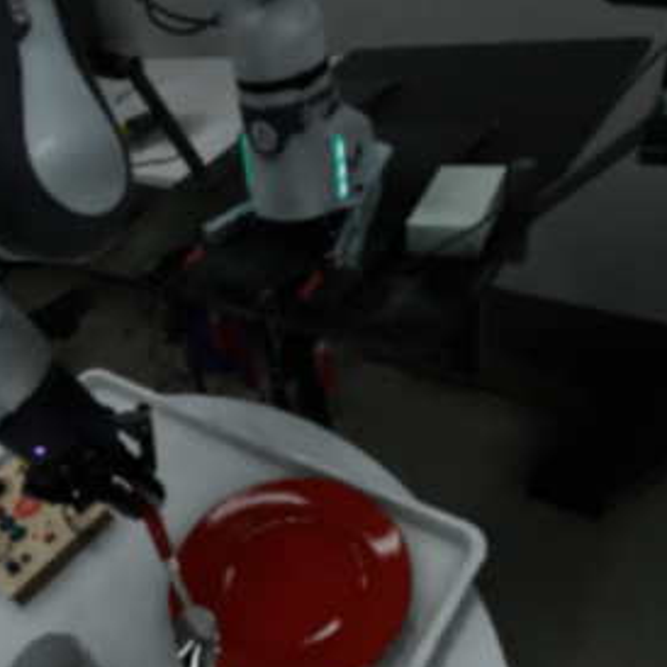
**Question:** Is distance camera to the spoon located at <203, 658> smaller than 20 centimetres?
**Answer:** no

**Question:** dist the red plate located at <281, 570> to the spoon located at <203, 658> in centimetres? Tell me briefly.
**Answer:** 17.8 centimetres

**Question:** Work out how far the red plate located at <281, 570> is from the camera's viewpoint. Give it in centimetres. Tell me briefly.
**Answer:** Estimated at 63.5 centimetres.

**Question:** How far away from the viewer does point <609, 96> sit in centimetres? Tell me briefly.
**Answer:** Depth: 108.1 centimetres.

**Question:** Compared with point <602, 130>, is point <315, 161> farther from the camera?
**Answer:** no

